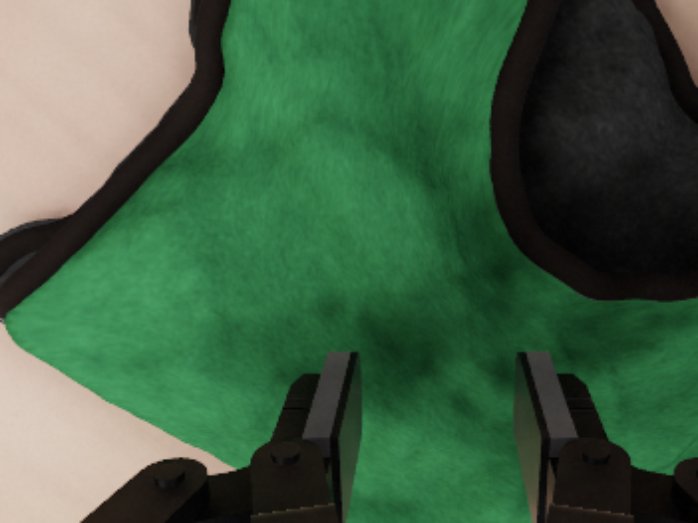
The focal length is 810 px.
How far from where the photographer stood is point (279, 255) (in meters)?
0.192

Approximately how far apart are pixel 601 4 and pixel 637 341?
7.9 cm

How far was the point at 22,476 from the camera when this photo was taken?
0.830 ft

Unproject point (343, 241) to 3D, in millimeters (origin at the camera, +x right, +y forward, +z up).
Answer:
(-1, 186, 5)

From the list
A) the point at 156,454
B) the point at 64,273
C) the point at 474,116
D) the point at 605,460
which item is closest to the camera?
the point at 605,460

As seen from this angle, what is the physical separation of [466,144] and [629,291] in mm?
51

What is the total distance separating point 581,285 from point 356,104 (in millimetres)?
66

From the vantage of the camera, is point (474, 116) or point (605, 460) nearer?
point (605, 460)

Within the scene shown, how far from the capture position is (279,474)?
0.134 meters

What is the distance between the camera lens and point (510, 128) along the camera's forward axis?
170mm

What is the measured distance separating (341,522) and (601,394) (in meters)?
0.076

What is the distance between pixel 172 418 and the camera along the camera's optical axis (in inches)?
8.29

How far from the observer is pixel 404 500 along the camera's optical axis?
224 millimetres

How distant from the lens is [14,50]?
20.7 cm

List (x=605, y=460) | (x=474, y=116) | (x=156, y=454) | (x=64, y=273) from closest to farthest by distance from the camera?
(x=605, y=460)
(x=474, y=116)
(x=64, y=273)
(x=156, y=454)

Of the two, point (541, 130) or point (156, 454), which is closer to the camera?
point (541, 130)

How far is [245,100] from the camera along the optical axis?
181mm

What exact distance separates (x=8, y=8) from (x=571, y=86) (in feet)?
0.445

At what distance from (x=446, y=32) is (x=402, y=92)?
1.7 cm

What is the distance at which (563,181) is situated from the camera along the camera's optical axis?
19.3cm

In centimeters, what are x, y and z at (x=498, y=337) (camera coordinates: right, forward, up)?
(3.6, 19.1, -1.8)

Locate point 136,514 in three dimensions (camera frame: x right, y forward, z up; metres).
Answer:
(-0.032, 0.127, -0.039)

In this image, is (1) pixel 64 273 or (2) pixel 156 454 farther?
(2) pixel 156 454
